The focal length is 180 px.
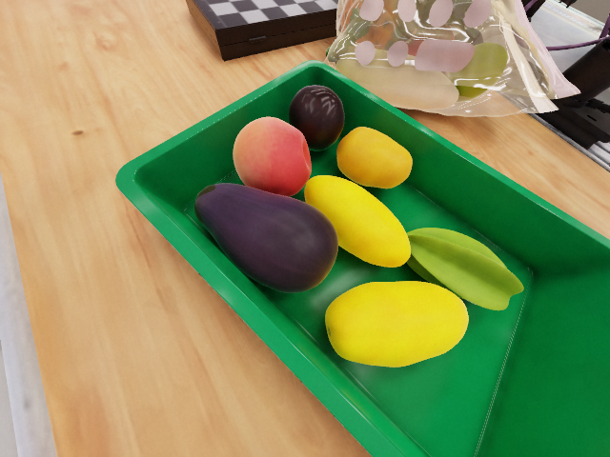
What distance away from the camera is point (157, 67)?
276 millimetres

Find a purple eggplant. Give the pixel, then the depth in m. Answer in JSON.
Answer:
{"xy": [267, 240], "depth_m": 0.112}

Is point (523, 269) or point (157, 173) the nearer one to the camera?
point (157, 173)

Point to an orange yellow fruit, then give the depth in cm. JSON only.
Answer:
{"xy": [369, 168], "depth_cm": 18.2}

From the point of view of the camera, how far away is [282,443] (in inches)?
5.36

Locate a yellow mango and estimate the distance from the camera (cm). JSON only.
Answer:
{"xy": [374, 237], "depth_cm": 14.9}

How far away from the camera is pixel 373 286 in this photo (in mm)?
142

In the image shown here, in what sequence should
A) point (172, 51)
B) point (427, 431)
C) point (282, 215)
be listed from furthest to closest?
point (172, 51) → point (427, 431) → point (282, 215)

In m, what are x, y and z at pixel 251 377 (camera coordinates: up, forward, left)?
(-0.125, 0.149, 0.045)

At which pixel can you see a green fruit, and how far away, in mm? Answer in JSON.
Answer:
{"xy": [435, 254], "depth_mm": 163}

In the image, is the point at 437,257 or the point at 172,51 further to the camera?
the point at 172,51

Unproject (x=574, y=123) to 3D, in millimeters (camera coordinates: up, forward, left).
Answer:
(175, 296, -447)

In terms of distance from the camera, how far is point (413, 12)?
0.679ft

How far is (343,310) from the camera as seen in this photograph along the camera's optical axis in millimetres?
127

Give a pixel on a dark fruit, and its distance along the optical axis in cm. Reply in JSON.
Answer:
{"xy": [311, 105], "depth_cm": 18.0}

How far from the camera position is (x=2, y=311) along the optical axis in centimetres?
16.2

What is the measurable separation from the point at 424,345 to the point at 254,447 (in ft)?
0.484

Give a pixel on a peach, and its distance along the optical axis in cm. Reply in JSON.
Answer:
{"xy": [280, 169], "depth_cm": 14.9}

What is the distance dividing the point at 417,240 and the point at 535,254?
14.3cm

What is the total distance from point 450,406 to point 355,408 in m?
0.121

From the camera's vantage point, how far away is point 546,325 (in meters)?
0.163

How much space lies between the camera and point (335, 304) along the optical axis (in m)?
0.137

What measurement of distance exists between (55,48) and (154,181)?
362 mm
